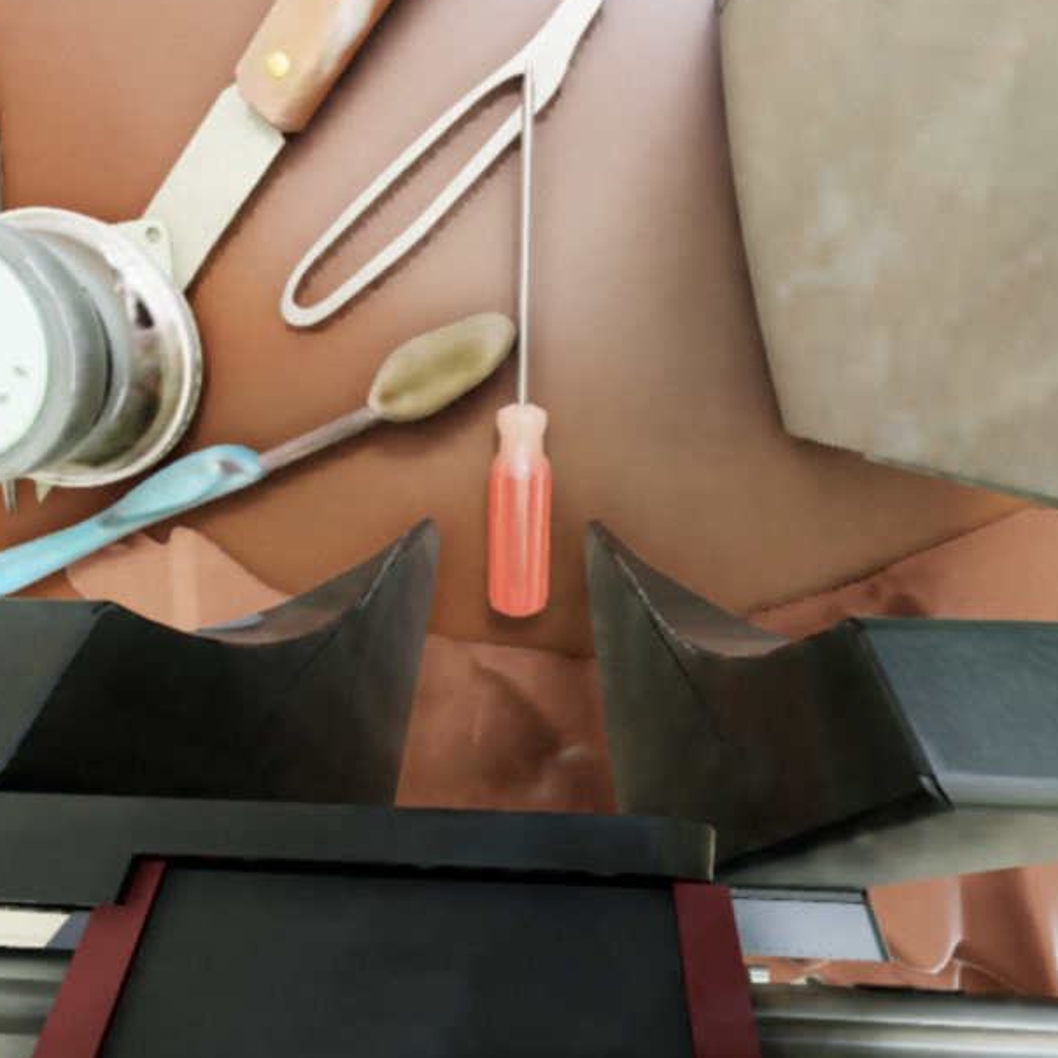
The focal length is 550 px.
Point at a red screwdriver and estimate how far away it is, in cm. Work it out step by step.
Position in the image: (524, 473)
Edges: (520, 159), (520, 616)
Apparent size = 616 - 159 = 457 px
Physical size ~ 12.1 cm
Distance from the camera = focal length * physical size / apparent size = 550 * 12.1 / 457 = 14.6 cm
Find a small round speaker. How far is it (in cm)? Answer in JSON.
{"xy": [27, 356], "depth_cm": 11.8}
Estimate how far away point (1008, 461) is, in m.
0.080
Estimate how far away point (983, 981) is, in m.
0.178
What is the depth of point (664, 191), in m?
0.146
